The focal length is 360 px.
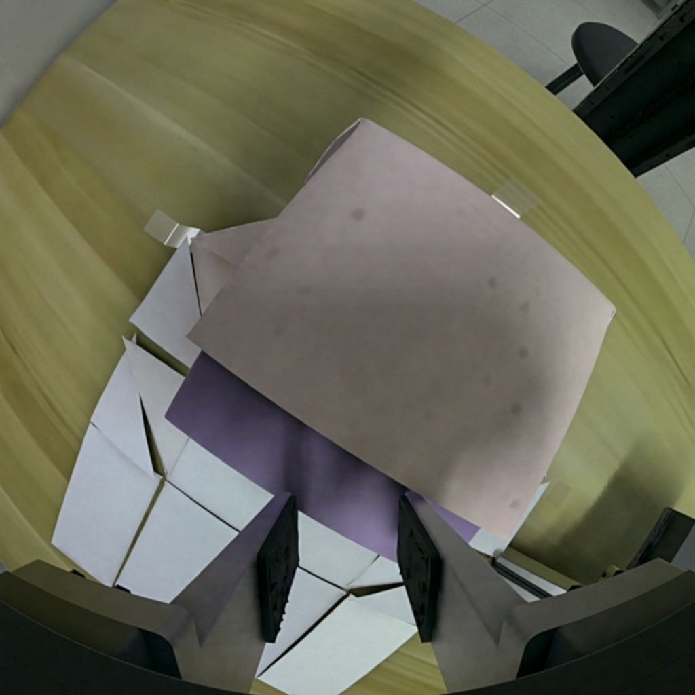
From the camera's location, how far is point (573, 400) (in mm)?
106

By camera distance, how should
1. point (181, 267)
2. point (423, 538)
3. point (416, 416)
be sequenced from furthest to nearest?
1. point (181, 267)
2. point (416, 416)
3. point (423, 538)

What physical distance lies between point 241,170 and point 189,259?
0.189 feet

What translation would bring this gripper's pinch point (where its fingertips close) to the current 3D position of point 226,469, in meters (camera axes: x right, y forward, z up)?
(-0.065, 0.075, -0.008)

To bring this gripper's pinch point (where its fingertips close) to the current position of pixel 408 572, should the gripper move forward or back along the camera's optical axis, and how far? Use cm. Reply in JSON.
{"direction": "back", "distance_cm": 2.4}

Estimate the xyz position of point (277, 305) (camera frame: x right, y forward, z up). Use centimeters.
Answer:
(-1.9, 9.8, 1.2)

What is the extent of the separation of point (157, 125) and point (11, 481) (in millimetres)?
286

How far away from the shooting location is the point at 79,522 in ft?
0.57

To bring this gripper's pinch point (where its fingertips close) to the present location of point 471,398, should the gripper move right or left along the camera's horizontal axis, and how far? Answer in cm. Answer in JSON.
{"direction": "right", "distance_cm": 3.7}

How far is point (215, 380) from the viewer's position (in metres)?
0.11

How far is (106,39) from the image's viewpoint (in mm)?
169

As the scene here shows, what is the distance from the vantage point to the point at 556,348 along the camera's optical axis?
0.349 ft

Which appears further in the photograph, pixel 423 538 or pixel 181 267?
pixel 181 267

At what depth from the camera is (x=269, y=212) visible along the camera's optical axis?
0.17 metres

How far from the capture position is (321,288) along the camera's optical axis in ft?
0.33

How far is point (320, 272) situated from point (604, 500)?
0.23 metres

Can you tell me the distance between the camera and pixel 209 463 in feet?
0.58

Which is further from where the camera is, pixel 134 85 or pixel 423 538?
pixel 134 85

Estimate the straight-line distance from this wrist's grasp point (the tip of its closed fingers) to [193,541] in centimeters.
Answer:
13.3

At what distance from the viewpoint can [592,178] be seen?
0.571 feet

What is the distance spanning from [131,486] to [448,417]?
0.19 m

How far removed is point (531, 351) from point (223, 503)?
0.553 ft

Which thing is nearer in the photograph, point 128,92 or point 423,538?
point 423,538

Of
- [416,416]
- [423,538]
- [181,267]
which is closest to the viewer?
[423,538]

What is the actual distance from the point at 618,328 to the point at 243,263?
213 millimetres

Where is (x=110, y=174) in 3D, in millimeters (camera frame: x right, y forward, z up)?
(-150, 173, 110)

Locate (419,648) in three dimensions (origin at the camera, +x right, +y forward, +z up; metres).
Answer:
(0.050, 0.183, -0.209)
